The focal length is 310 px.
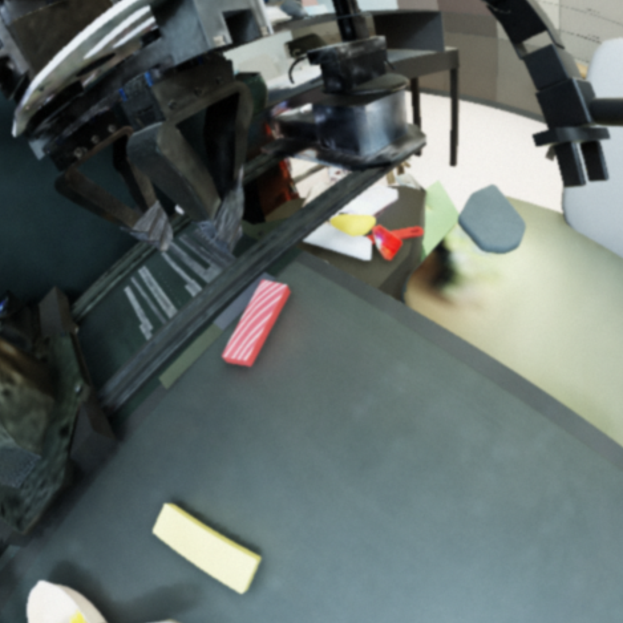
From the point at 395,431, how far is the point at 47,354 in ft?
1.08

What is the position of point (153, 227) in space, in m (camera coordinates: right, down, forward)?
(-0.093, -0.050, 0.161)

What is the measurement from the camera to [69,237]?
0.31 m

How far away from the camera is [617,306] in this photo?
37.9cm

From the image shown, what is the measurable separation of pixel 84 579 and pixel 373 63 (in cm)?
60.3

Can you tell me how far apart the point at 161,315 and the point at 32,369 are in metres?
0.14

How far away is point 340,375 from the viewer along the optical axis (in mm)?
209

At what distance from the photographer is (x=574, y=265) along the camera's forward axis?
0.46 m

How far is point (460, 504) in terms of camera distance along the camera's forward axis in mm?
140

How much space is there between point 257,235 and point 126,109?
0.812ft

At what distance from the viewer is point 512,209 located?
0.51m

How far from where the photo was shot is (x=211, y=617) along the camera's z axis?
0.12 m

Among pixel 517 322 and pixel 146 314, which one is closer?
pixel 146 314

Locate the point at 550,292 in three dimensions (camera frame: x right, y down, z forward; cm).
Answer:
(42.7, -3.7, 43.6)

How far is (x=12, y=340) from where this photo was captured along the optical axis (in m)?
0.22

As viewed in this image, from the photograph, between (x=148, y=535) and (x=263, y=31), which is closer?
(x=263, y=31)

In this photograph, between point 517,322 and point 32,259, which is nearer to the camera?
point 32,259
